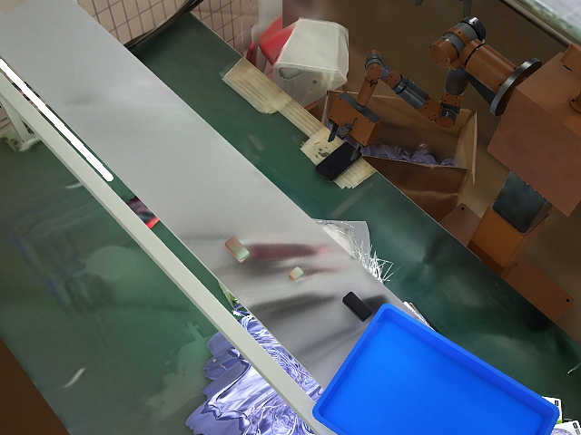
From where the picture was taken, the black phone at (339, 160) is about 2.28 meters away.
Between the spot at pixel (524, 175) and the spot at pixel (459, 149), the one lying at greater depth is the spot at pixel (459, 149).
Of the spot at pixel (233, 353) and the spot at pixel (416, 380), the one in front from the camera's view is the spot at pixel (416, 380).
